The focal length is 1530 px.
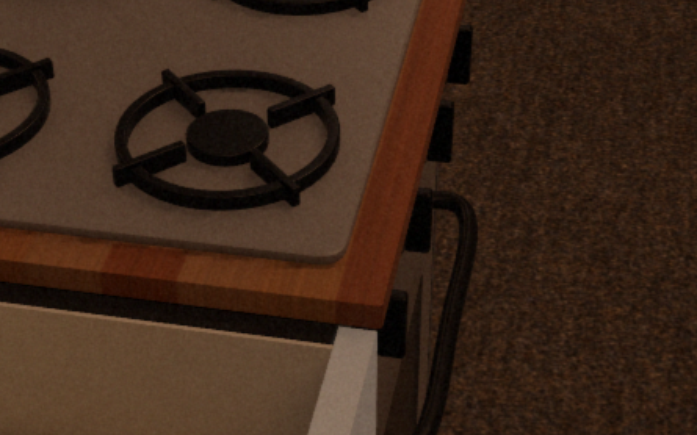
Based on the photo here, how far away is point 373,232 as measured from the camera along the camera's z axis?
0.58 m

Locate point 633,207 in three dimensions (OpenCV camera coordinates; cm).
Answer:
(26.9, -0.9, 146.7)

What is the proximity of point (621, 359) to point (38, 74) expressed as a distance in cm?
76.5

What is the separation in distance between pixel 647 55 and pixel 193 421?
1188mm

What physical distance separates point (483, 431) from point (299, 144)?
0.66 metres

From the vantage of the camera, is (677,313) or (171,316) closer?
(171,316)

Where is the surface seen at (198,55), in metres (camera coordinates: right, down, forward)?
(-0.067, -0.072, 0.676)

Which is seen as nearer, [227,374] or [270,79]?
[227,374]

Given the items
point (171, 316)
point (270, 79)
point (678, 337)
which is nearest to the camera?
point (171, 316)

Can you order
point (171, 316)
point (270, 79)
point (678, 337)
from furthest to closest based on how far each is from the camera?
point (678, 337)
point (270, 79)
point (171, 316)

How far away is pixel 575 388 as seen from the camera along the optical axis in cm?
127.2

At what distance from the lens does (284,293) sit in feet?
1.82

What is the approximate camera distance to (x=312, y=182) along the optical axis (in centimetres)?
59.8

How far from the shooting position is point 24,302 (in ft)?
1.86

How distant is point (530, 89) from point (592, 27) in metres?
0.15

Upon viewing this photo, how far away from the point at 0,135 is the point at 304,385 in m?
0.17

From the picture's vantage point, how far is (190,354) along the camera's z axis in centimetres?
56.4

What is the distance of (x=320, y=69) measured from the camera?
666mm

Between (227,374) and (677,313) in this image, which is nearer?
(227,374)

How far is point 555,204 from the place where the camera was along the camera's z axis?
1.47 m

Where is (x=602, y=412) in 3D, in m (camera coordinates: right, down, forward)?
(0.205, 0.158, 1.250)

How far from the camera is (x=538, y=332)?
1.33m

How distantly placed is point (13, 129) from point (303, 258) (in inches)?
5.84
